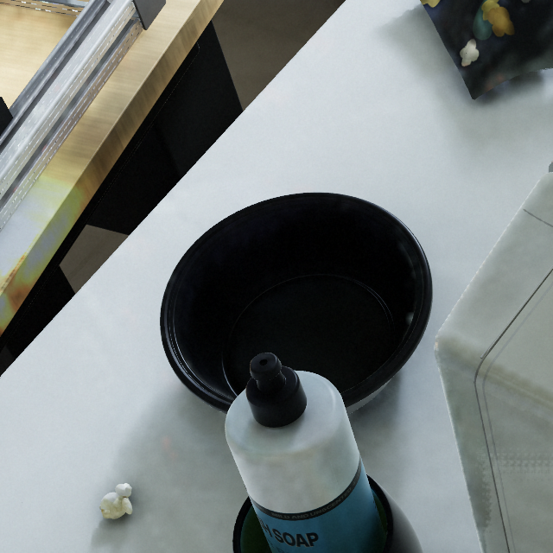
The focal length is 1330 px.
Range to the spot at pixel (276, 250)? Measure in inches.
37.0 in
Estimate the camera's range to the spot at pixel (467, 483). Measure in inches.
23.5 in
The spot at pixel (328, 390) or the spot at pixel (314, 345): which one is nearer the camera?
the spot at pixel (328, 390)
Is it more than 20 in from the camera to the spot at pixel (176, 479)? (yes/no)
yes
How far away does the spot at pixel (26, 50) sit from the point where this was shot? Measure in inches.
46.2 in
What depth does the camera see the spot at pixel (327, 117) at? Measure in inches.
41.0 in
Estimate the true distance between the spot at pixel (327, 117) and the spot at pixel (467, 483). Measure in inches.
19.6 in
